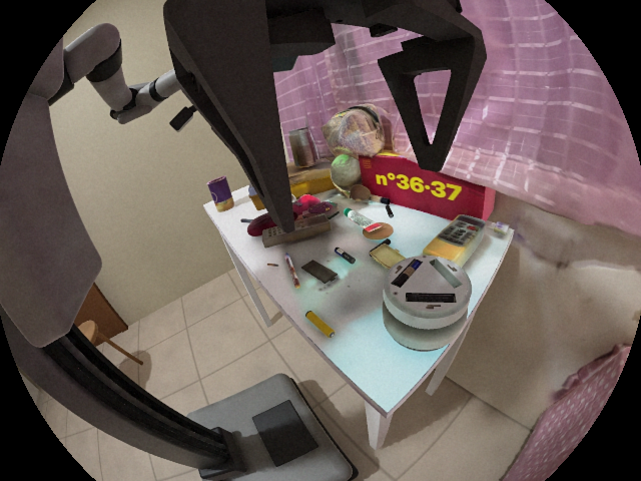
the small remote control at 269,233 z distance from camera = 42.9 centimetres
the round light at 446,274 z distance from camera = 21.0 centimetres
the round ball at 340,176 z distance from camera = 53.0 centimetres
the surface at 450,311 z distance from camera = 16.9 centimetres
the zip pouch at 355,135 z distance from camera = 45.6 centimetres
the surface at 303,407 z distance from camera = 60.6 centimetres
